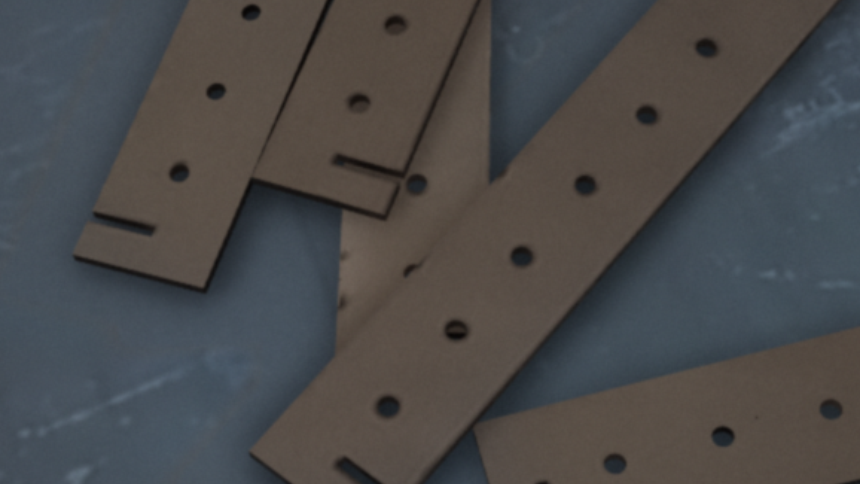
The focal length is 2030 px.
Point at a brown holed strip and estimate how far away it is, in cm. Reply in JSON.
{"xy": [640, 167], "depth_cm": 47.2}
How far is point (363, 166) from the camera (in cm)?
48.2
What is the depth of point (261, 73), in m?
0.497
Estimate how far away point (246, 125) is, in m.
0.490
